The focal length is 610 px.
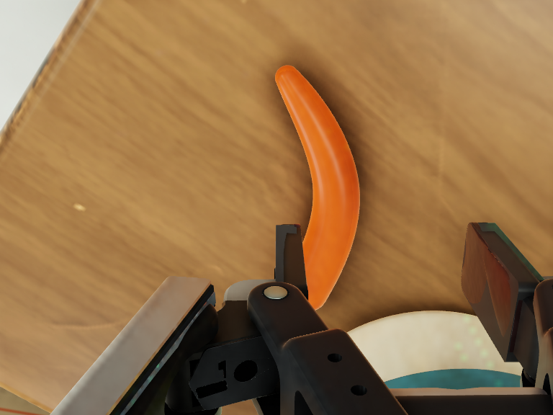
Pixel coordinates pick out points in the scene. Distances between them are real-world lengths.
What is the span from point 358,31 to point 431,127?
0.041 metres

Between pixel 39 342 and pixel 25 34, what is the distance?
651 mm

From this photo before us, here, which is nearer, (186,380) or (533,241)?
(186,380)

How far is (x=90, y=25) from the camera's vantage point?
0.192m

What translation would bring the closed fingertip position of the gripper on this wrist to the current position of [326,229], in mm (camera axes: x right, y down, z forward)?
(-13, -5, 27)

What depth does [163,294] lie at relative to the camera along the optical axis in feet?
0.387

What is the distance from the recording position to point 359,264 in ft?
0.745

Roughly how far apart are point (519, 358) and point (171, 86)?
0.131m

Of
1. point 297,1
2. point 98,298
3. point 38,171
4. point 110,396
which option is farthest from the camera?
point 98,298

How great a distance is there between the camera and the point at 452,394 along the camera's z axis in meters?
0.102

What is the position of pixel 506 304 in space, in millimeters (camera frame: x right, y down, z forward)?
(53, 22, 141)

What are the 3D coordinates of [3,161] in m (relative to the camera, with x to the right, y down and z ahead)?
(-0.093, -0.016, 0.210)

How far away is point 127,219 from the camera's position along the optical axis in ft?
0.718

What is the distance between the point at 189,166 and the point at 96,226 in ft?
0.136

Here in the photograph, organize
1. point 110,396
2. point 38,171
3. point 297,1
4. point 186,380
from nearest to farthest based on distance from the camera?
point 110,396 → point 186,380 → point 297,1 → point 38,171

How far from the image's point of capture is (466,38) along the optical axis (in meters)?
0.194

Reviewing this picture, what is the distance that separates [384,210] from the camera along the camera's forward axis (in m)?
0.218

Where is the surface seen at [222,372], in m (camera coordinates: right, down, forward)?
(-0.011, 0.033, 0.122)

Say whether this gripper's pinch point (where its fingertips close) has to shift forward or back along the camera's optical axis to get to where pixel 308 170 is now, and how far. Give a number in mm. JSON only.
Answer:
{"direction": "forward", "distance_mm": 37}

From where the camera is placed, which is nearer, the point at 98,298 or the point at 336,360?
the point at 336,360

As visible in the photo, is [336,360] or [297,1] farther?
[297,1]

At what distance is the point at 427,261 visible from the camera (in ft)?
0.743

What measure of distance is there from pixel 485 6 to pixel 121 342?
151mm

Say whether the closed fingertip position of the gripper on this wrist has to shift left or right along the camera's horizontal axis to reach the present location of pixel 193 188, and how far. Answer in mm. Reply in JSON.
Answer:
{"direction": "left", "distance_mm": 59}

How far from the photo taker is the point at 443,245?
224 millimetres

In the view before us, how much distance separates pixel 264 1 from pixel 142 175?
0.071 m

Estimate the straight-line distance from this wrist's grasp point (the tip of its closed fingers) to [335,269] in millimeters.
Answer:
35
